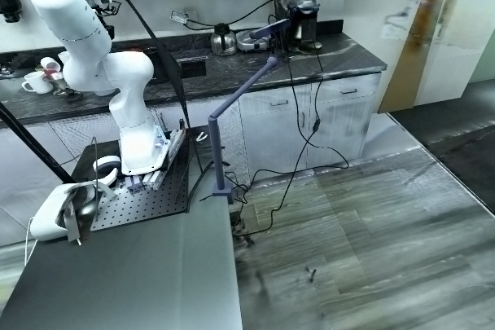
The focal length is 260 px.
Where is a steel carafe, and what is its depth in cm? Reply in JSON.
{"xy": [225, 35], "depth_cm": 157.3}
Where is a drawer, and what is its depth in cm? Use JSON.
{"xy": [357, 85], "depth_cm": 154.7}
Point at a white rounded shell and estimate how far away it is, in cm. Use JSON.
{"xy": [76, 195], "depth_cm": 93.0}
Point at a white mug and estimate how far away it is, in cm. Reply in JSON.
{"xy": [45, 85], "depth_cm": 128.4}
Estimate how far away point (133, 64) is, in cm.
81.1
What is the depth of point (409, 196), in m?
1.814
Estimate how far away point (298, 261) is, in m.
1.478
